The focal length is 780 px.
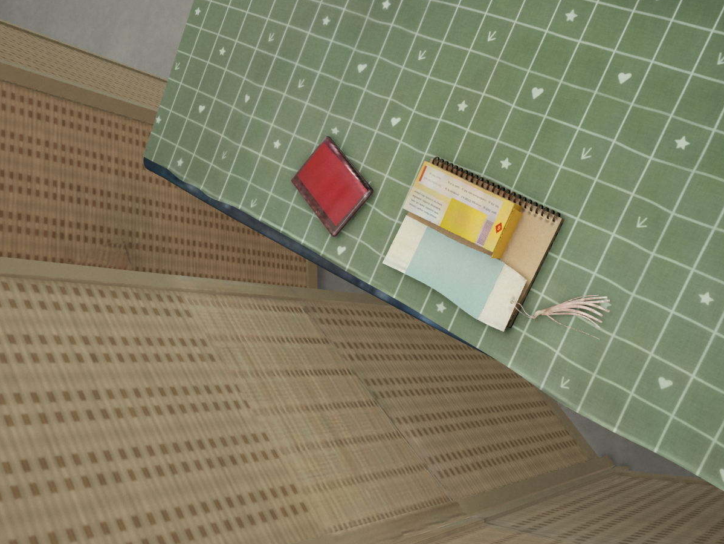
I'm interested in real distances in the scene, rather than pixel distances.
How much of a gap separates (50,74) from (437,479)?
1065mm

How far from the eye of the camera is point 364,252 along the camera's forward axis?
110.9 cm

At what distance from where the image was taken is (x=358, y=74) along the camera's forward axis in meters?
1.14

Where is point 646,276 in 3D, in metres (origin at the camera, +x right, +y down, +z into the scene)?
(0.317, 0.005, 0.878)

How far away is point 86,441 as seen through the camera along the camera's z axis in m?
0.74

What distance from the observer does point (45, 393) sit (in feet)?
2.47

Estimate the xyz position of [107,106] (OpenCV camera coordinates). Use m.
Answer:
(-0.505, -0.329, 1.552)

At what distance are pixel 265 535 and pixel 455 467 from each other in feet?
1.42

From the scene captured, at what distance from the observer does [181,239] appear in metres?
1.68

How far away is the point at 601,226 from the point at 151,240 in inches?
39.31

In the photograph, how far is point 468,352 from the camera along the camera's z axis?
1523 millimetres

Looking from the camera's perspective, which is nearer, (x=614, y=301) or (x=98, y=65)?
(x=614, y=301)

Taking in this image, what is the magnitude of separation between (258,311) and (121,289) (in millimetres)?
226

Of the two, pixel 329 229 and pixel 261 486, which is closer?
pixel 261 486

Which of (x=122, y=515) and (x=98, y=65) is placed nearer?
(x=122, y=515)

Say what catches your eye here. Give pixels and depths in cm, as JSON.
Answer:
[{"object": "yellow box", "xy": [459, 212], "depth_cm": 98.6}]

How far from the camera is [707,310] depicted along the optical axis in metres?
0.84

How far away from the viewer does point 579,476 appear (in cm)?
143.8
